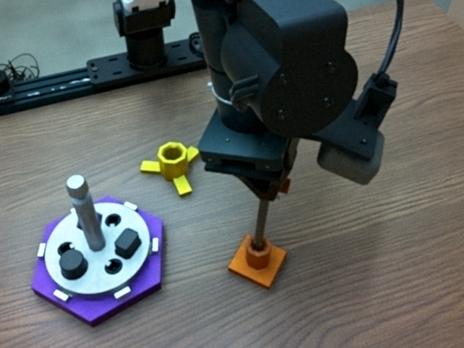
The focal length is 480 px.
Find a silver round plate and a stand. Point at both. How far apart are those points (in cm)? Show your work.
Silver round plate: pixel (90, 241), depth ≈ 50.8 cm
Stand: pixel (250, 265), depth ≈ 52.1 cm
Difference across the image ≈ 17.5 cm
Depth difference = 52.1 - 50.8 = 1.3 cm
Total distance = sqrt(difference across the image^2 + depth difference^2) = sqrt(17.5^2 + 1.3^2) = 17.5 cm
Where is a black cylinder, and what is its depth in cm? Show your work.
Position in the image: (74, 260)
Edges: (67, 251), (79, 278)
Apparent size = sqrt((79 - 67)^2 + (278 - 251)^2) = 30 px
Physical size ≈ 3.1 cm
Depth = focal length * physical size / apparent size = 480 * 3.1 / 30 = 49.6 cm
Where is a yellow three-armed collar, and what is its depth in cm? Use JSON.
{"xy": [172, 172], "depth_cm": 61.5}
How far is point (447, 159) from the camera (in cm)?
62.7
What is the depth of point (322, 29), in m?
0.23
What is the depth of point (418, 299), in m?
0.49
